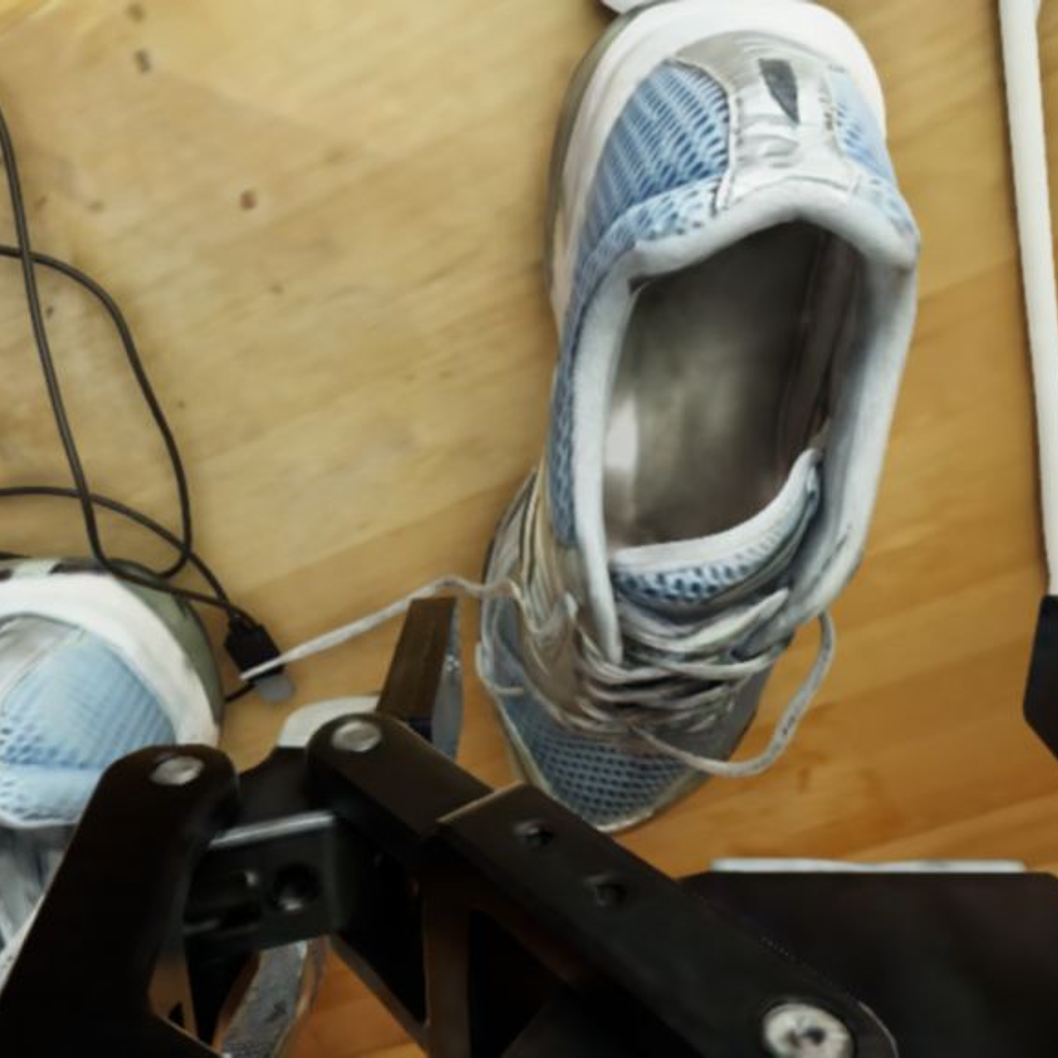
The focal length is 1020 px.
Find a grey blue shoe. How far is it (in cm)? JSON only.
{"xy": [748, 412], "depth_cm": 29.8}
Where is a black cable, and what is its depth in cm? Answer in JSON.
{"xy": [245, 652], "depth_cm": 37.0}
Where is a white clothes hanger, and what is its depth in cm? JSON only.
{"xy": [1035, 210], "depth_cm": 27.8}
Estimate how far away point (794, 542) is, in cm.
23.2
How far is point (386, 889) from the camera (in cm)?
11.3
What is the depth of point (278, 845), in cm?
10.7
